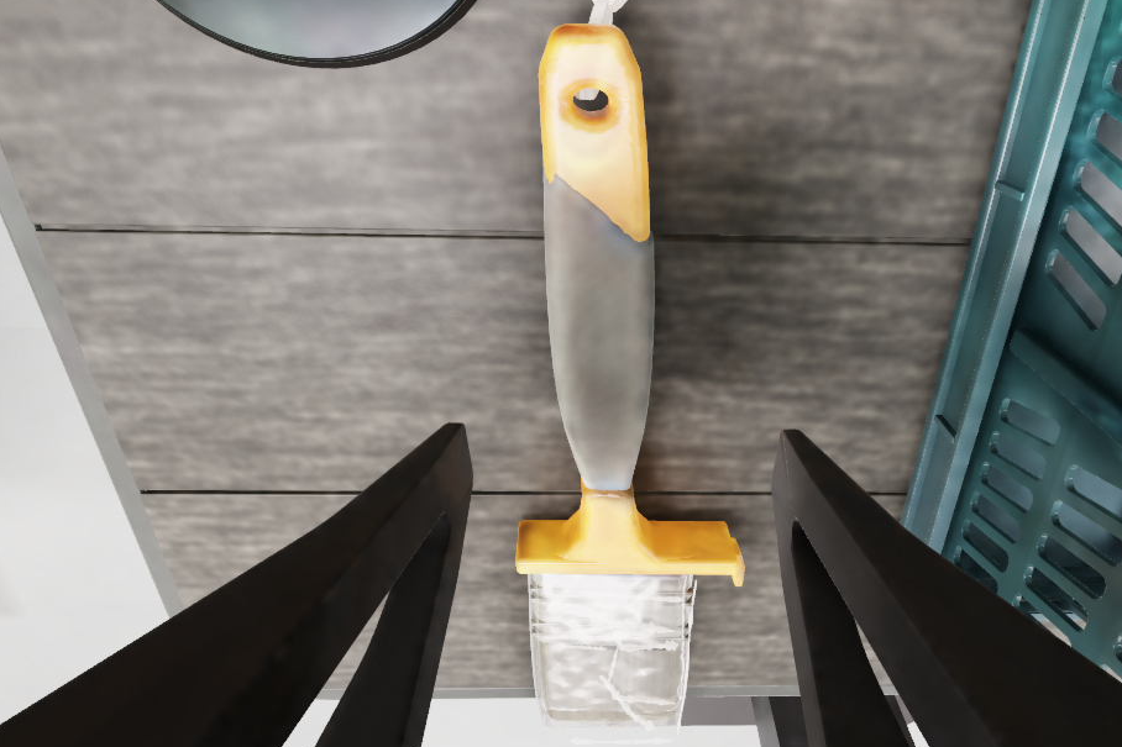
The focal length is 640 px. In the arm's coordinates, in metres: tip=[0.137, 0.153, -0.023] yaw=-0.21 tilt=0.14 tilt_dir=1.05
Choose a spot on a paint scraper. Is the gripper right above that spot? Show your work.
Paint scraper: pixel (602, 676)
Spot straight below the gripper: (619, 351)
Offset right in the picture ≈ -0.004 m
Offset up in the picture ≈ -0.121 m
Picture right, in the arm's axes = (cos(yaw), sin(yaw)) = (cos(-0.21), sin(-0.21)) = (0.978, -0.208)
Picture up, in the arm's axes = (-sin(yaw), cos(yaw)) = (0.208, 0.978)
Move = offset right · picture right + offset up · picture up = -0.004 · (0.978, -0.208) + (-0.121) · (0.208, 0.978) = (-0.029, -0.118) m
Goal = tip + move = (0.137, 0.153) + (-0.029, -0.118) = (0.108, 0.035) m
Length of the move = √((-0.029)² + (-0.118)²) = 0.122 m
Lined up (within 0.02 m)? 0.122 ≥ 0.02, so no
